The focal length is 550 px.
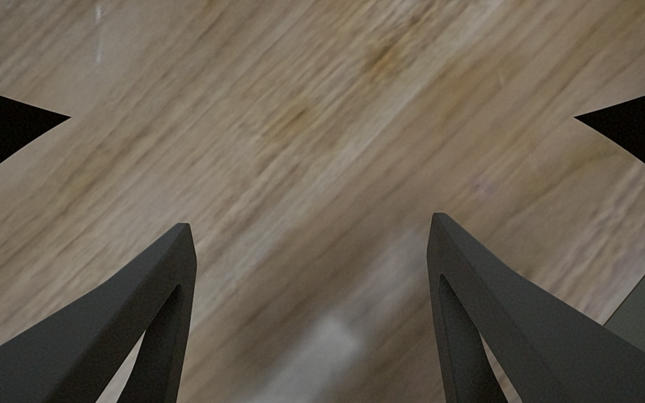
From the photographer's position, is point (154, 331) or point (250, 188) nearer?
point (154, 331)

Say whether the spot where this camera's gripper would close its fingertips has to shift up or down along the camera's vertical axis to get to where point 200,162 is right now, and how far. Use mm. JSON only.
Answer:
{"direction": "up", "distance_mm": 24}

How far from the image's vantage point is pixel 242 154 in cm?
21.0

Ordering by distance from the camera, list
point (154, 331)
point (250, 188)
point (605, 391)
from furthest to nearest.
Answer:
point (250, 188), point (154, 331), point (605, 391)

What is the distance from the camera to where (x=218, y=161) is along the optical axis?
0.689 feet

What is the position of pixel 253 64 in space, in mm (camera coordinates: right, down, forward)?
(-27, -54, 217)

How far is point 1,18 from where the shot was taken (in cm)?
22.0

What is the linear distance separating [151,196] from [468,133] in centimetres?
12.4

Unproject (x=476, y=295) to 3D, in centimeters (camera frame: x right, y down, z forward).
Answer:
(2.7, 1.7, 9.5)

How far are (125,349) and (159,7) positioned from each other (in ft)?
0.553

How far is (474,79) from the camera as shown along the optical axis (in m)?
0.216

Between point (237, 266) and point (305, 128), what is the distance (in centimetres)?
5.9

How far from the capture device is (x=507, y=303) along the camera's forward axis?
0.085 m

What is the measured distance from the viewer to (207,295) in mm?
201

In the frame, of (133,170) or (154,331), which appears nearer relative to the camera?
(154,331)

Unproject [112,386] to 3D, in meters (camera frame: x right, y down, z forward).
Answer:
(-0.076, 0.066, 0.196)

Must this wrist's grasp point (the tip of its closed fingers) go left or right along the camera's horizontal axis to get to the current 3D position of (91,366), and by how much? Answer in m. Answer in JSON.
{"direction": "left", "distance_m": 0.031}

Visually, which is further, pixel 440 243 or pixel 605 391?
pixel 440 243

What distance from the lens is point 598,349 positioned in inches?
2.87

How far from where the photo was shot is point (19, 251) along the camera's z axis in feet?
0.670

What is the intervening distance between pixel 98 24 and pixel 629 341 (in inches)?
44.19

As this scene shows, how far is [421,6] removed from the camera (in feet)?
0.724

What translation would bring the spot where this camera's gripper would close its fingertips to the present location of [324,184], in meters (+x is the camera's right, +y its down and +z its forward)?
(0.003, -0.015, 0.075)

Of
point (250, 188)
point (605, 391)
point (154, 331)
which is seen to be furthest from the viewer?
point (250, 188)

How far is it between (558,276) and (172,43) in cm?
17.4

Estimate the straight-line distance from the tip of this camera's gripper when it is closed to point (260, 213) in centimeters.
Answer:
7.6

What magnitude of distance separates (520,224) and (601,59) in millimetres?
75
